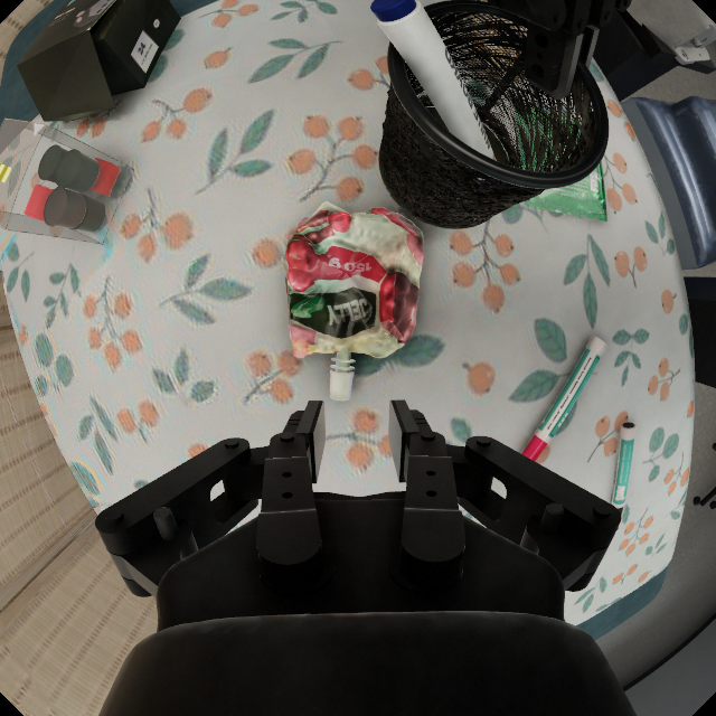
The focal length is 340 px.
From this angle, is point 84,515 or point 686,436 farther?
point 84,515

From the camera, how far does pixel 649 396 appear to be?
263mm

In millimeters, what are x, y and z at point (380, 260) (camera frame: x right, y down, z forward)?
(15, -62, 209)

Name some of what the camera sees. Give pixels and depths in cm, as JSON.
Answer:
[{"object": "white teal marker", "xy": [627, 440], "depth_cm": 25.6}, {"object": "black cardboard box", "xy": [83, 91], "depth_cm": 15.6}, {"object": "pouch", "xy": [358, 300], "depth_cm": 22.1}, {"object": "clear plastic box", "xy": [57, 176], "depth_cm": 14.3}, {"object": "black mesh pen cup", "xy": [430, 168], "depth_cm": 11.3}]

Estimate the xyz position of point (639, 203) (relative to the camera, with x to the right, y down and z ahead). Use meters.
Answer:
(0.281, -0.155, 0.229)

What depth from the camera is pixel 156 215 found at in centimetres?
22.9

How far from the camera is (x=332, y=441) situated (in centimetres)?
26.3

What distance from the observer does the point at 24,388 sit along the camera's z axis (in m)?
0.419

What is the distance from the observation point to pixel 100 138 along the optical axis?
211 millimetres

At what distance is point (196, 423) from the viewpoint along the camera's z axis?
0.259 meters

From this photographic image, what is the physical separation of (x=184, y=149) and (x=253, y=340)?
0.581 feet

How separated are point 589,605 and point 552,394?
0.385 meters

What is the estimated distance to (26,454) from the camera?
16.13 inches

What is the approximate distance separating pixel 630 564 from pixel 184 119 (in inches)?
29.55

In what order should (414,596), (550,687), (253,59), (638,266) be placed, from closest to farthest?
1. (550,687)
2. (414,596)
3. (253,59)
4. (638,266)

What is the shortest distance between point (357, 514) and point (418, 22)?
0.136 meters

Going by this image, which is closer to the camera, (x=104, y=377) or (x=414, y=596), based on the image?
(x=414, y=596)

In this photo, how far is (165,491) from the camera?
0.075 metres
